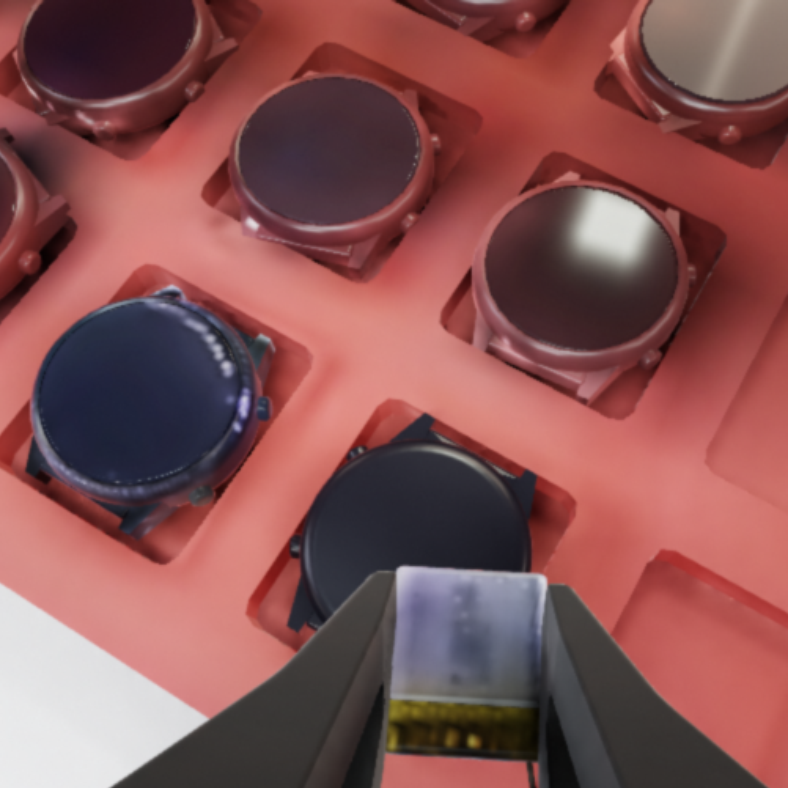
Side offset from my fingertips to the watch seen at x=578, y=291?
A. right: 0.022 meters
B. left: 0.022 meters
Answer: A.
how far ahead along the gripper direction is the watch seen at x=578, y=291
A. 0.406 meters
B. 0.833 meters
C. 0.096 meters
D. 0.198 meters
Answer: C.
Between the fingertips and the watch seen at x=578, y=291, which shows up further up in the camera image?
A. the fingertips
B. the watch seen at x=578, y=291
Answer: B.
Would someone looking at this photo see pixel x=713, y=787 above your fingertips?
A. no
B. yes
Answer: A.
